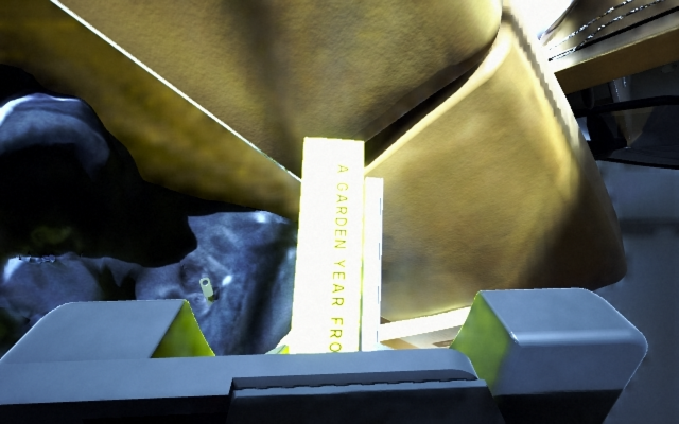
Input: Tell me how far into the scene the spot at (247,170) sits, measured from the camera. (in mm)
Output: 318 mm
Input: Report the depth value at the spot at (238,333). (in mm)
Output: 321 mm
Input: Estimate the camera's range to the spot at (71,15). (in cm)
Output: 19.3 cm
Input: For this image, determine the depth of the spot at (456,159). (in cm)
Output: 35.5 cm
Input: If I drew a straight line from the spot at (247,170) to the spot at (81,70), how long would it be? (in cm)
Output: 14.0 cm
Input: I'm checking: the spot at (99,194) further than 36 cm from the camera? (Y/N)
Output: N
